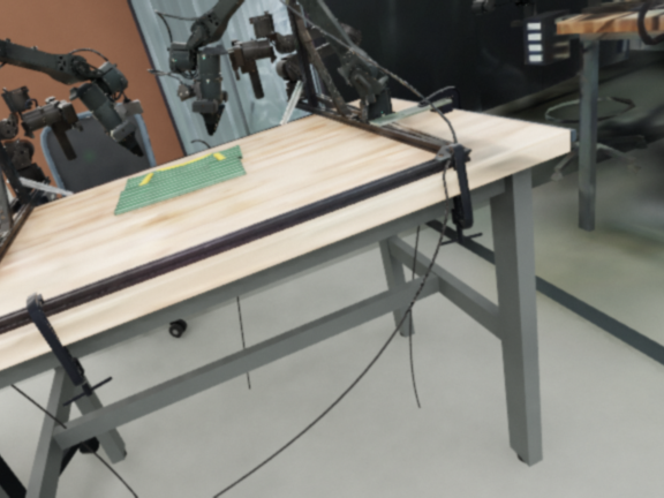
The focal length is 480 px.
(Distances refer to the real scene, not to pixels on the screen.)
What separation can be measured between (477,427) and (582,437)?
0.260 metres

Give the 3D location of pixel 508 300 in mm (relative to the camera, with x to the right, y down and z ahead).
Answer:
(373, 109, 1058)

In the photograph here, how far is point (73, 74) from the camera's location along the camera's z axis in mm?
1083

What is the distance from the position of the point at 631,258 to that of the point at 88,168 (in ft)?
7.803

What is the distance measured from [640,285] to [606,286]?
10.2 centimetres

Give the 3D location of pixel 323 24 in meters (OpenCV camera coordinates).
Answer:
(-0.021, -0.498, 1.076)

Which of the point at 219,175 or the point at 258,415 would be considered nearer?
the point at 219,175

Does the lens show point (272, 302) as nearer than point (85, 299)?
No

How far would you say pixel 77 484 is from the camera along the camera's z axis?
59.80 inches

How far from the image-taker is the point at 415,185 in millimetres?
797

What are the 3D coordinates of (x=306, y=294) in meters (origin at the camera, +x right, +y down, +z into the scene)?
(-0.123, 0.212, 2.246)

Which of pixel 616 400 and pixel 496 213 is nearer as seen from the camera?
pixel 496 213

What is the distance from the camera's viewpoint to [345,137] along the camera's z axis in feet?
3.773

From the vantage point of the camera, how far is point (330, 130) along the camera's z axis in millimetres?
1242

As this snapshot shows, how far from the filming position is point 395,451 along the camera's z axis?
1.402 meters

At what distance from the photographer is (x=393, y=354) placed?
176.3 centimetres

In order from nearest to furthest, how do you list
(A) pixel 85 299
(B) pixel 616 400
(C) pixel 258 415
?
(A) pixel 85 299, (B) pixel 616 400, (C) pixel 258 415

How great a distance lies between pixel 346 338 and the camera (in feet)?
6.234

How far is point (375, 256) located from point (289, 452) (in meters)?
1.166

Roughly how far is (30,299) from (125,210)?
41.7 cm

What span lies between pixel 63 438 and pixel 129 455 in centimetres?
53.1

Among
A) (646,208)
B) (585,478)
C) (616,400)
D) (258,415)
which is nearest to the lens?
(585,478)

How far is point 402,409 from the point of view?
1531 mm
